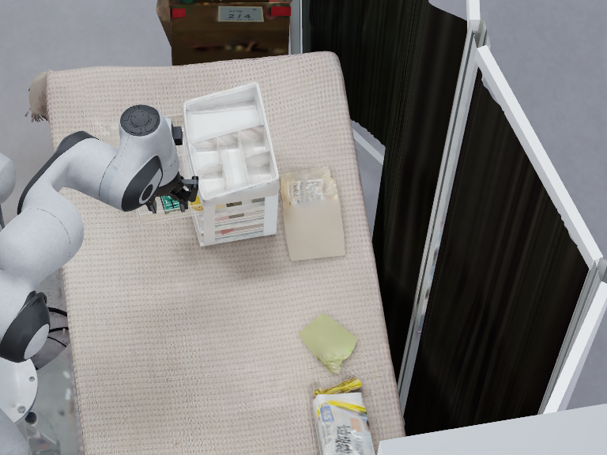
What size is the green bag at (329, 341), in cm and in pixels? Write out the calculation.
Physical size: about 9.9 cm
Edge pixels: (310, 322), (346, 357)
Apparent size = sqrt((346 - 310)^2 + (357 - 322)^2) = 50 px
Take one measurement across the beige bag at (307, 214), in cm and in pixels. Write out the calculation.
Physical size: about 11.3 cm
Edge pixels: (283, 218), (340, 210)
Apparent size = sqrt((340 - 283)^2 + (218 - 210)^2) = 58 px
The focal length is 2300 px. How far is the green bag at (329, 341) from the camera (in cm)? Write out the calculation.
Depth = focal length * physical size / apparent size = 2300 * 9.9 / 50 = 455.4 cm
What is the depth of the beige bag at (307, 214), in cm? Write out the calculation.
Depth = focal length * physical size / apparent size = 2300 * 11.3 / 58 = 448.1 cm
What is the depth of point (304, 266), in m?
4.484
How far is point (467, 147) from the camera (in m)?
3.734
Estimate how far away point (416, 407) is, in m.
4.777
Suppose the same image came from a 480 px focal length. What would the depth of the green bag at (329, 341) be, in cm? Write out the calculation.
Depth = focal length * physical size / apparent size = 480 * 9.9 / 50 = 95.0 cm
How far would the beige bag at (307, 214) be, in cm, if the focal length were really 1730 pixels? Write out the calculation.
Depth = focal length * physical size / apparent size = 1730 * 11.3 / 58 = 337.1 cm
